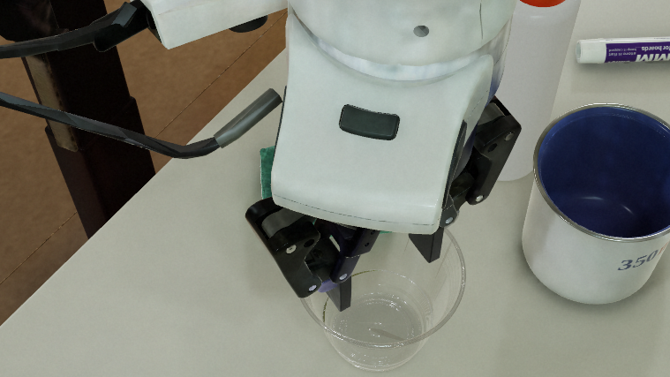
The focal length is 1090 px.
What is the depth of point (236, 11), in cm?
45.3
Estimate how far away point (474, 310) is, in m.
0.679
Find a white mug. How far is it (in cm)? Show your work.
Location: (602, 198)
Opposite edges: (598, 303), (626, 105)
Span in pixels = √((626 − 598)² + (303 − 105)²) = 200 px
Actual span ≈ 12.2 cm
Depth = focal length × actual span ÷ span in pixels = 1090 × 12.2 ÷ 200 = 66.5 cm
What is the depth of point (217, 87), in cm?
171.3
